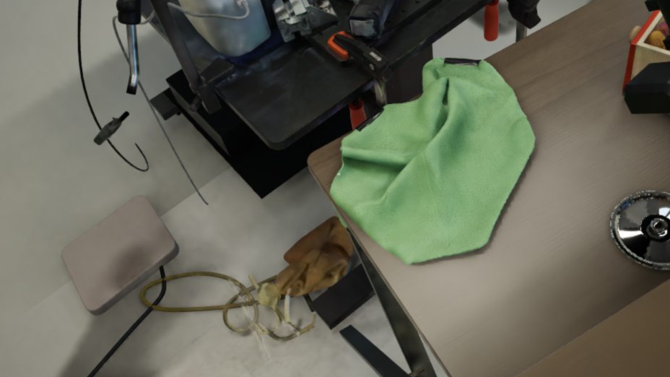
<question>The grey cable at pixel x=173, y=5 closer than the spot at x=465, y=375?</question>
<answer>Nope.</answer>
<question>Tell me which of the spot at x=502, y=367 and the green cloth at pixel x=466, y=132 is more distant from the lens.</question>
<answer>The green cloth at pixel x=466, y=132.</answer>
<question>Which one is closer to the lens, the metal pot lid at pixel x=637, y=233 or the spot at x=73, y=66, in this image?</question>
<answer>The metal pot lid at pixel x=637, y=233.</answer>
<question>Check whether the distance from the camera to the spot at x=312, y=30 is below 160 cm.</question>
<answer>Yep.</answer>
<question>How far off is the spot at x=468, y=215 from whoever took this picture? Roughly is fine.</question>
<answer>~81 cm.</answer>
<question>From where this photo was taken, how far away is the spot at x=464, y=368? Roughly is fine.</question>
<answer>~72 cm.</answer>
